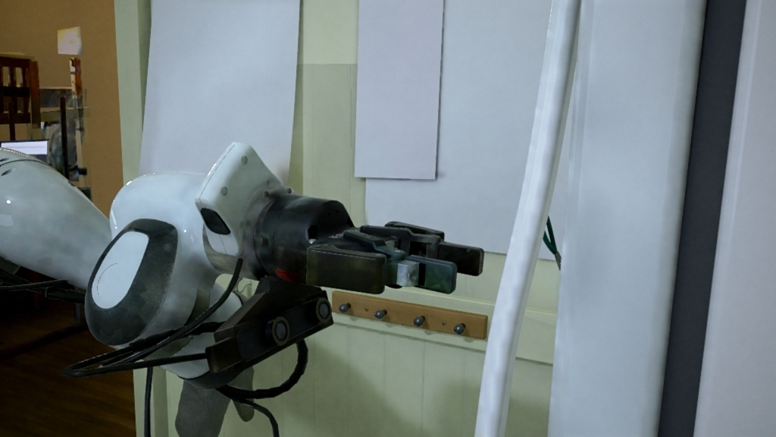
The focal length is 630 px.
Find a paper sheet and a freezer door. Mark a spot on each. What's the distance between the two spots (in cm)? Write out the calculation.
Paper sheet: pixel (402, 139), depth ≈ 116.3 cm
Freezer door: pixel (643, 95), depth ≈ 29.8 cm
Offset across the image ≈ 12.9 cm
Depth offset = 116.3 − 29.8 = 86.5 cm
Total distance = √(offset across the image² + depth offset²) = √(12.9² + 86.5²) = 87.5 cm
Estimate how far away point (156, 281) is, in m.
0.518
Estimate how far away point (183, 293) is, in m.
0.534
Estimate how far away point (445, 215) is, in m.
1.156
